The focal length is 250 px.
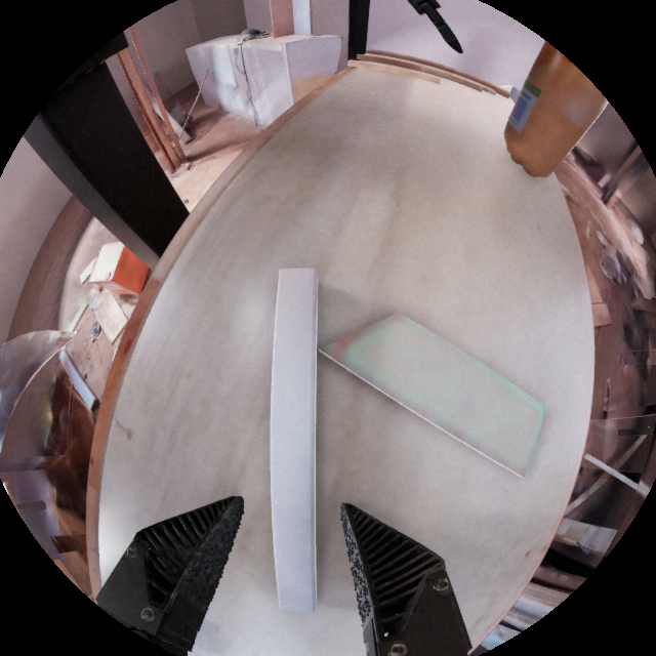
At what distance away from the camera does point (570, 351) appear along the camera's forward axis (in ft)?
0.44

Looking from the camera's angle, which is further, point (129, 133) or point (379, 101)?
point (129, 133)

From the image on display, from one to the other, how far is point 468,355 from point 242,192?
20.7 centimetres

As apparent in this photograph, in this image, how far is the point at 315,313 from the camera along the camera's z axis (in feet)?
0.42

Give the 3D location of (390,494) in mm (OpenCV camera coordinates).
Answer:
(35, 93, 114)

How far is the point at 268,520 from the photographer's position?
0.11m

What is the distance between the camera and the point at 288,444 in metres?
0.11

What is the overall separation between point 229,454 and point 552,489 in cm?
23.3

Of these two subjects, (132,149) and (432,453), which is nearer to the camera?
(432,453)

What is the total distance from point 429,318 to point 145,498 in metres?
0.23

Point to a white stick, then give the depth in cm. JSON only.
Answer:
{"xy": [288, 318], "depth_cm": 12.5}

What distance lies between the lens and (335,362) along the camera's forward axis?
0.449 ft

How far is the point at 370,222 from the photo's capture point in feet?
0.54

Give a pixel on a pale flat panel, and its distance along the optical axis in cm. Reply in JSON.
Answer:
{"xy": [418, 379], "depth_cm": 12.8}

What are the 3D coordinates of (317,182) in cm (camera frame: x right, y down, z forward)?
(-0.9, -11.8, 17.8)

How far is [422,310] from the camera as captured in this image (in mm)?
145

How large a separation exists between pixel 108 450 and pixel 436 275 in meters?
0.27

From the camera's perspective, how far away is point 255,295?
149 millimetres

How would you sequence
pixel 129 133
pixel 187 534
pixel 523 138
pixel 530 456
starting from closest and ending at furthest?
1. pixel 187 534
2. pixel 530 456
3. pixel 523 138
4. pixel 129 133
